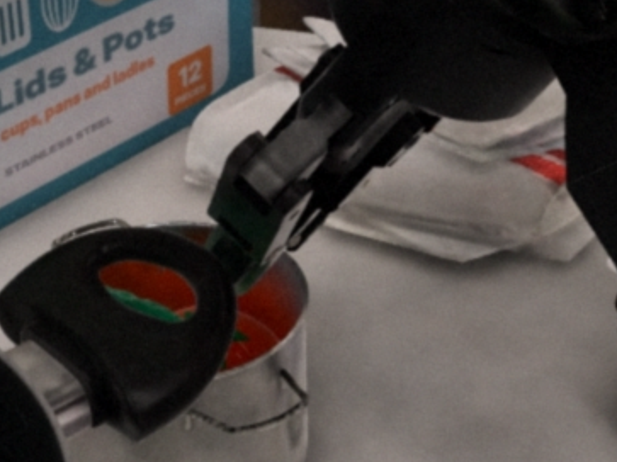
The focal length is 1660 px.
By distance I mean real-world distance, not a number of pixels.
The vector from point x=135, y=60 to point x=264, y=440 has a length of 10 inches.
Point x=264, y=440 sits 22 inches from the camera.
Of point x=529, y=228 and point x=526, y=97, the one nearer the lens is point x=526, y=97.
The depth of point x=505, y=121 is 27 inches.
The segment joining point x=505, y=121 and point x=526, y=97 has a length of 9 inches.
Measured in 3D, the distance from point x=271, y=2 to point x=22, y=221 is 28 inches.
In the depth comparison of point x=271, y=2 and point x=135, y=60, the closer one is point x=135, y=60.
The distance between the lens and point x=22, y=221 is 29 inches.
